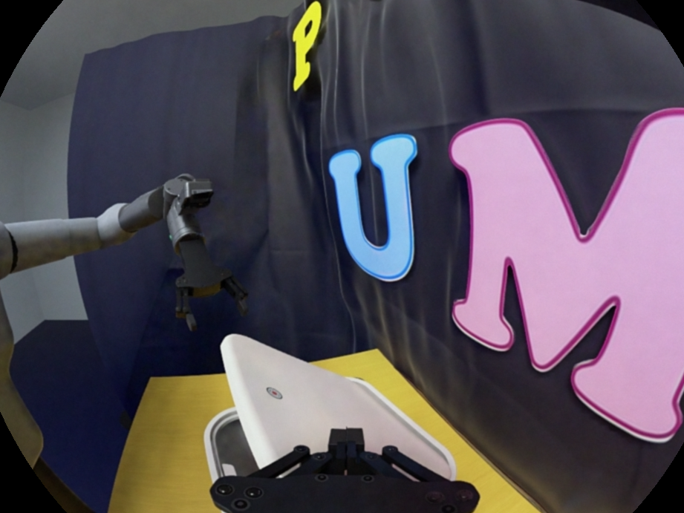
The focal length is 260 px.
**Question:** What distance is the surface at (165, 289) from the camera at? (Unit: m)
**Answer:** 1.013 m

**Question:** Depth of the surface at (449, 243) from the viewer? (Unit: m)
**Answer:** 0.388 m

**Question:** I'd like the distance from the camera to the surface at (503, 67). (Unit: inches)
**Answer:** 8.2 in

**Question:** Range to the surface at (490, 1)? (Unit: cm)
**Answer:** 17.6 cm

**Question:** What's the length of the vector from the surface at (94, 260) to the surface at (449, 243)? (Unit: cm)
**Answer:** 144.0 cm

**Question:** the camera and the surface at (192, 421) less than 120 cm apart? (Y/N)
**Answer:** Y

